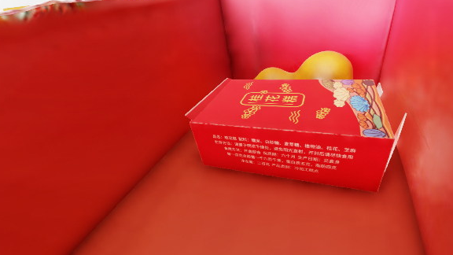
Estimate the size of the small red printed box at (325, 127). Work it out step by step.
Real size ≈ 12.6 cm
Opposite edges: (193, 107), (397, 139)
Apparent size = sqrt((397 - 193)^2 + (139 - 107)^2) = 206 px
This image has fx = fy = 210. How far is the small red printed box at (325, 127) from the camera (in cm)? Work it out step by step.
Distance from the camera = focal length * real size / apparent size = 210 * 12.6 / 206 = 12.8 cm
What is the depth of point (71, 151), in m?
0.12
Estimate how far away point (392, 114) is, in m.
0.17
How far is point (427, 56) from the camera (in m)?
0.11
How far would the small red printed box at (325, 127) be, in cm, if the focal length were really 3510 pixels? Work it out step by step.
Distance from the camera = focal length * real size / apparent size = 3510 * 12.6 / 206 = 214.7 cm
